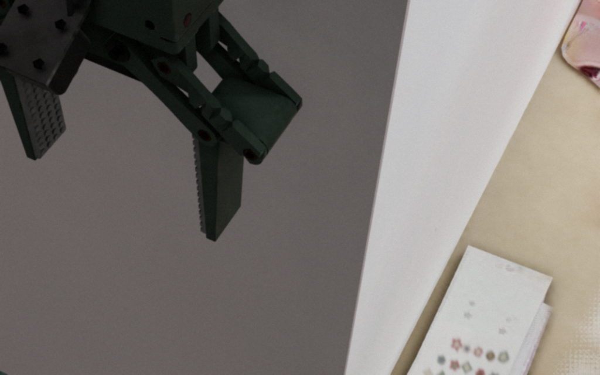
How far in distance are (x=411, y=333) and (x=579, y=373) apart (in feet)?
0.47

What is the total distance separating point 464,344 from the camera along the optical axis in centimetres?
91.5

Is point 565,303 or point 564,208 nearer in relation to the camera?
point 565,303

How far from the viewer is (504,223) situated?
1.00 metres

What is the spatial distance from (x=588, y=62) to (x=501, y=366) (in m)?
0.37

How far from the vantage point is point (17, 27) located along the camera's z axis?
0.39m

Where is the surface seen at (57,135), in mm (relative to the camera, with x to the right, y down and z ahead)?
(-114, -25, 518)

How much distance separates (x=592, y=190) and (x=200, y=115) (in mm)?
689

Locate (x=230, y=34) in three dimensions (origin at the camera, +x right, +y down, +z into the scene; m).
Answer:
(-0.026, -0.058, 0.420)

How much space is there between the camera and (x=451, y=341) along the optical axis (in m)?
0.92

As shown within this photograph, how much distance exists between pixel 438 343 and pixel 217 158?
51.7cm

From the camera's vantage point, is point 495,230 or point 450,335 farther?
point 495,230

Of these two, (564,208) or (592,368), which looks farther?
(564,208)

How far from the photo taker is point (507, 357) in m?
0.91

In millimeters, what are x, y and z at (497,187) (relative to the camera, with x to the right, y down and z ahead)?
(185, 0, 1029)

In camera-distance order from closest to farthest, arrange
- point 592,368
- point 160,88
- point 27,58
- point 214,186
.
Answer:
point 27,58, point 160,88, point 214,186, point 592,368

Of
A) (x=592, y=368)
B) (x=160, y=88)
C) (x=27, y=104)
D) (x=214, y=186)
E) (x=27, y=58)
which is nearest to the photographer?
(x=27, y=58)

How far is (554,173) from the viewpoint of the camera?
3.419 ft

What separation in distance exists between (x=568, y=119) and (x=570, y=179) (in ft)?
0.24

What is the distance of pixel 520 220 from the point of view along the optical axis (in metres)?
1.01

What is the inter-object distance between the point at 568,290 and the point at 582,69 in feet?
0.88

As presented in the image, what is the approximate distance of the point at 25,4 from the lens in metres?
0.39

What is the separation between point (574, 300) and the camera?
0.96m
